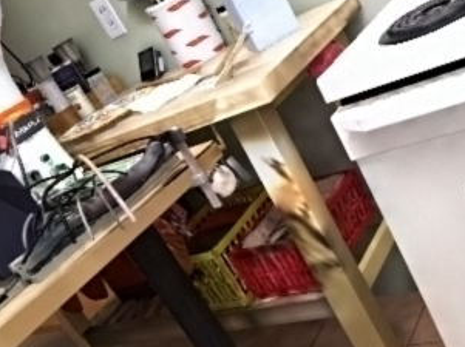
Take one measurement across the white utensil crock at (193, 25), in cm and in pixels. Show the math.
True size ≈ 13.1 cm
Opposite edges: (165, 41), (209, 17)
Size in the image = √((209 − 165)² + (41 − 17)²) = 50 px
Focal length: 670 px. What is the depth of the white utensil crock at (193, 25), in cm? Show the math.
Distance = focal length × true size ÷ size in the image = 670 × 13.1 ÷ 50 = 175.5 cm
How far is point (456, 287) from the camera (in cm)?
114.0
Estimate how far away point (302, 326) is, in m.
2.285
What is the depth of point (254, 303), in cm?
174.7
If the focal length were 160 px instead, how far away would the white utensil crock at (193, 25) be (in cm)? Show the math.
Distance = focal length × true size ÷ size in the image = 160 × 13.1 ÷ 50 = 41.9 cm
